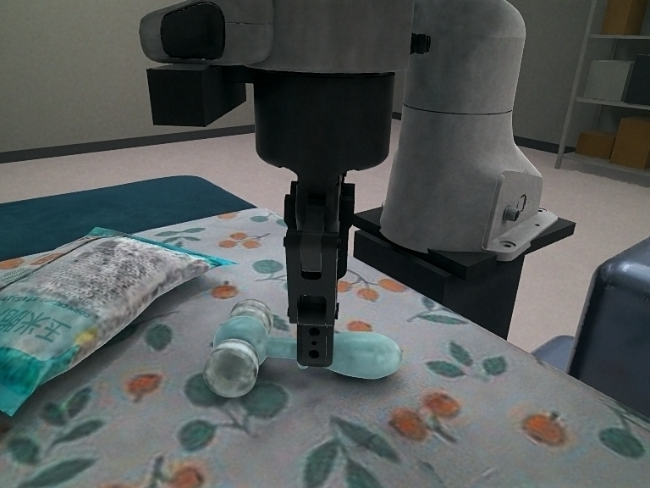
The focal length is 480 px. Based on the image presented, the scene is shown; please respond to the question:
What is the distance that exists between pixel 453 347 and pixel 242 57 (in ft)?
0.84

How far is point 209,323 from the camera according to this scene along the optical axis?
1.262 ft

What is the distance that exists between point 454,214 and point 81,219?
17.31 inches

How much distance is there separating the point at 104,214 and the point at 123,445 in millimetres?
394

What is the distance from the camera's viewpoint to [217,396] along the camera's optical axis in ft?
1.01

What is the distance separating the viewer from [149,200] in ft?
2.13

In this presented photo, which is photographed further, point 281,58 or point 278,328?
point 278,328

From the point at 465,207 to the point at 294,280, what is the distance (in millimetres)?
291

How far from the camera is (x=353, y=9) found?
203 millimetres

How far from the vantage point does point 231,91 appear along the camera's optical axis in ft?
0.88

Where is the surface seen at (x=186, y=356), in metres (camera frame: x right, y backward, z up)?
(-0.100, -0.346, -0.081)

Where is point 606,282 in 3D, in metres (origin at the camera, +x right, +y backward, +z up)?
(0.273, -0.463, -0.037)

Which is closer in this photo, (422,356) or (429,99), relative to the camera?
(422,356)

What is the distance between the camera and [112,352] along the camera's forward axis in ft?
1.14

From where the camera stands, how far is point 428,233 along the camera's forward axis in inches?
19.31

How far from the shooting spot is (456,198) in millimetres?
474

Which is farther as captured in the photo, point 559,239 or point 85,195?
point 85,195
